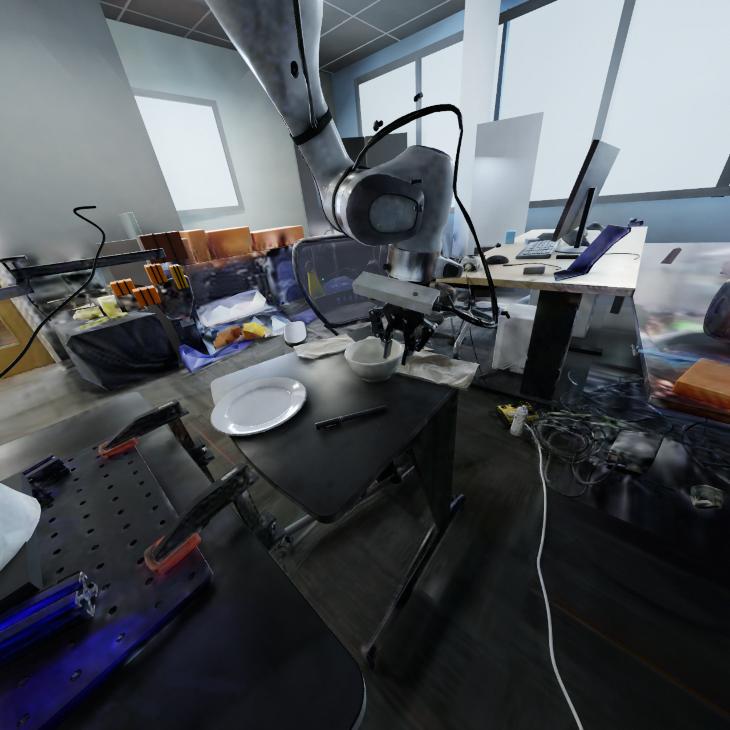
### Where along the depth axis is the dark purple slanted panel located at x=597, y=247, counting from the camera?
1.061 m

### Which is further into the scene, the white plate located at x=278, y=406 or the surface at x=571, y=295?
The surface at x=571, y=295

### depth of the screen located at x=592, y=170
1.261 m

